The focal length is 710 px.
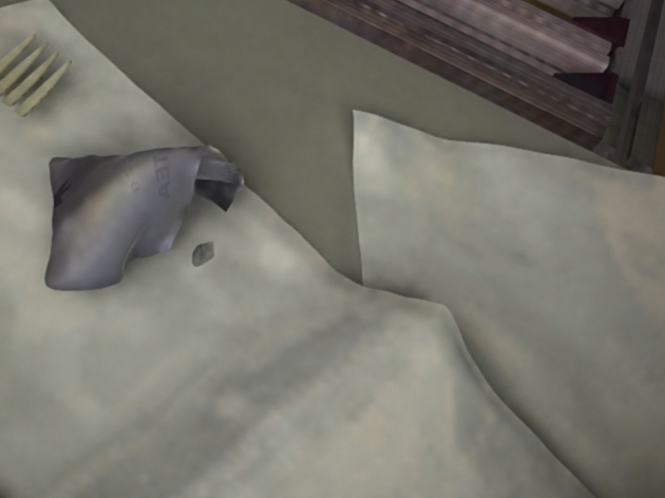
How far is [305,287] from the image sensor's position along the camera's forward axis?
0.245 metres

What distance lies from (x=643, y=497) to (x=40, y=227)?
0.207 metres

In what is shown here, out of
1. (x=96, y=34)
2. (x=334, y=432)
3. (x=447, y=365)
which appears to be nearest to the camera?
(x=334, y=432)

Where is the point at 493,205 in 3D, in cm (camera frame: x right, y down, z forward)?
(6.6, -1.8, 29.8)

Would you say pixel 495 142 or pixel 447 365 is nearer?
pixel 447 365

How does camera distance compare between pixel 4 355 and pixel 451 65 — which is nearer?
pixel 4 355

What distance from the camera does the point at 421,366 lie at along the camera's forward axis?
0.703 ft

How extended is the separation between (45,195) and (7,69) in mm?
67

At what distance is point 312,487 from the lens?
187 mm

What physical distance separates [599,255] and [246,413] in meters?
0.167

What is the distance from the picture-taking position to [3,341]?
20.4 cm

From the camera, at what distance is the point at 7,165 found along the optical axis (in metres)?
0.235

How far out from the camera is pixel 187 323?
0.734ft

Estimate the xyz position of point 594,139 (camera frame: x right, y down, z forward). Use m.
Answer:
(0.145, -0.061, 0.400)

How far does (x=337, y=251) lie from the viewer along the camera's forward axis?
26.2 cm

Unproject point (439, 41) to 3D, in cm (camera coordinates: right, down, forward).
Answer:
(6.5, -12.7, 42.9)

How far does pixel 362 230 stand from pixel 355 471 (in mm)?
98

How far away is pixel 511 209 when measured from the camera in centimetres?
29.8

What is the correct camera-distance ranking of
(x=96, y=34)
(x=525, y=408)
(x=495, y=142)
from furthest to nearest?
(x=495, y=142), (x=96, y=34), (x=525, y=408)

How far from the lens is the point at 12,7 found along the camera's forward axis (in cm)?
28.4

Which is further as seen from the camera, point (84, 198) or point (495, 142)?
point (495, 142)

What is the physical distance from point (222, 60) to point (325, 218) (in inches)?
3.69

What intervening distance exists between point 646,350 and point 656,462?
0.044 m
